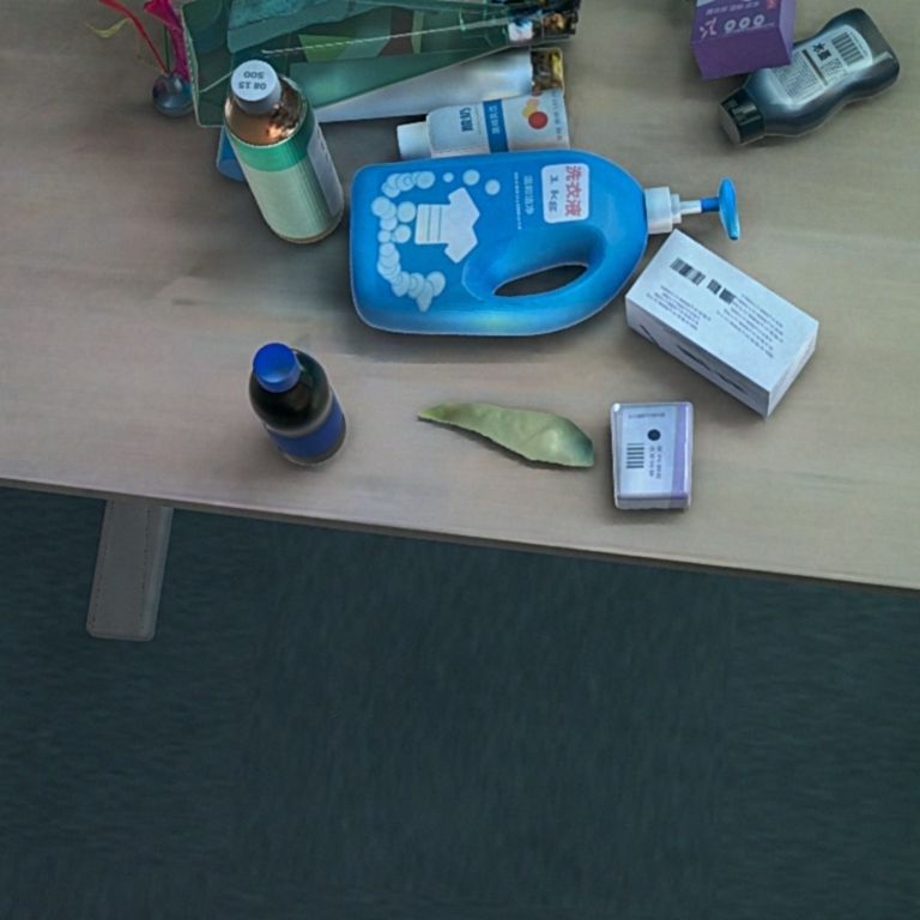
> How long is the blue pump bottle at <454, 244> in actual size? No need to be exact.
Approximately 0.2 m.
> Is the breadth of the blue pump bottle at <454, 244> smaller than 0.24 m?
yes
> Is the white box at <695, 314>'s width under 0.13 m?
yes
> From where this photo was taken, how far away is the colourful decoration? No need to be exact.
Approximately 1.7 m.
